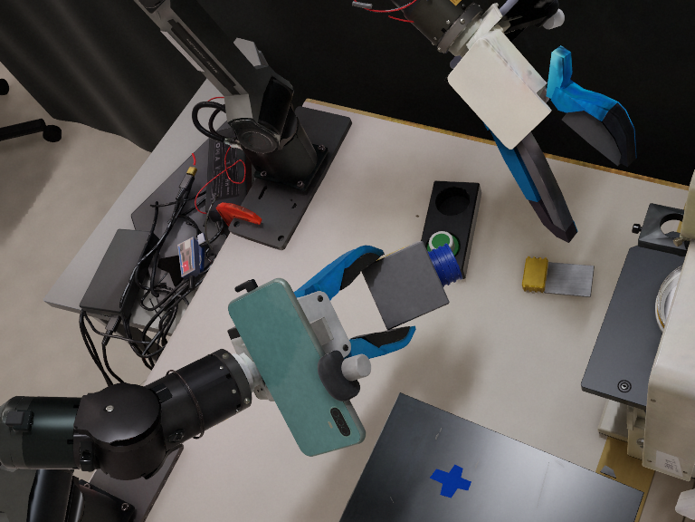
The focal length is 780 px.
### distance camera the circuit box at 188,267
Measure in cm.
120

### From the camera, how far is the cube at 414,294? Measure in cm.
79

### For this image, is the flat rectangular slab at 575,280 less than 160 cm away from the camera? Write 1 for yes and 0 for no.
1

### camera to the power supply at 122,247 distance pls
Measure in cm.
126

